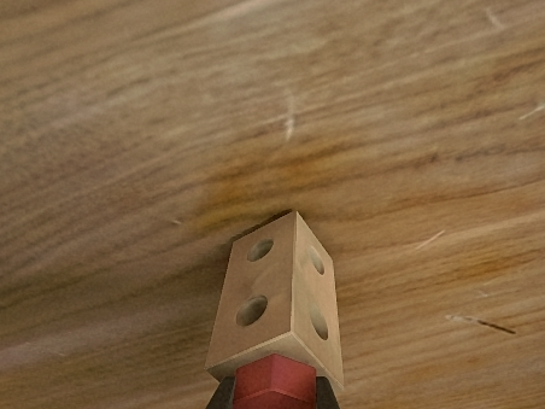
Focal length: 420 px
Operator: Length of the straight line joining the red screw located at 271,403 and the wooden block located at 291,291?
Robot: Approx. 3.1 centimeters.
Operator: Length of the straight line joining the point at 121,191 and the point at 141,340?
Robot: Approx. 8.6 centimeters.
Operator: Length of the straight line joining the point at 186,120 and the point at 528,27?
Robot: Approx. 11.4 centimeters.
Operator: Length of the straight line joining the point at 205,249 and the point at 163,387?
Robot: Approx. 10.1 centimeters.
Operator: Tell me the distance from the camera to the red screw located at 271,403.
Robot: Approx. 10.7 centimeters.
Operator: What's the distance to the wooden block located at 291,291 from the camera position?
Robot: Approx. 12.4 centimeters.
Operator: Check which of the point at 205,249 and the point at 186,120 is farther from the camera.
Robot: The point at 205,249.
